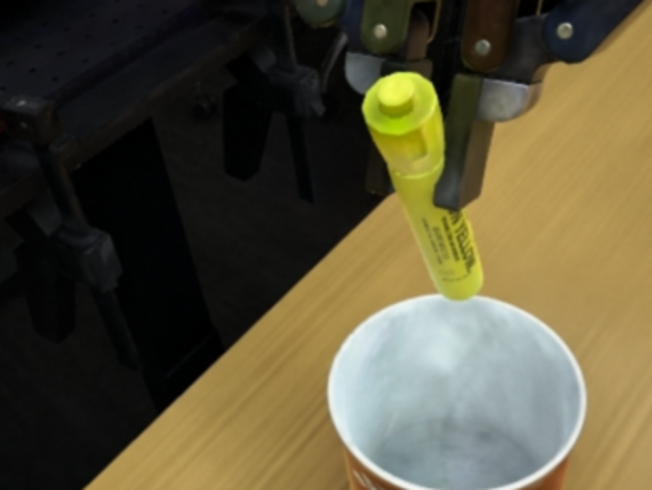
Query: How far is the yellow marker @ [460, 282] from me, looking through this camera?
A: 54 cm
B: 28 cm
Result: B
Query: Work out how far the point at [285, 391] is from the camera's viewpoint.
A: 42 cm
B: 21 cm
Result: A
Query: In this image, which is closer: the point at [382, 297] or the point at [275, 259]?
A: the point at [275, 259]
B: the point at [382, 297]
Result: B
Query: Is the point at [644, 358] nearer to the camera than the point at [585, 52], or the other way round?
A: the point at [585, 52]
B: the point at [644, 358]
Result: A
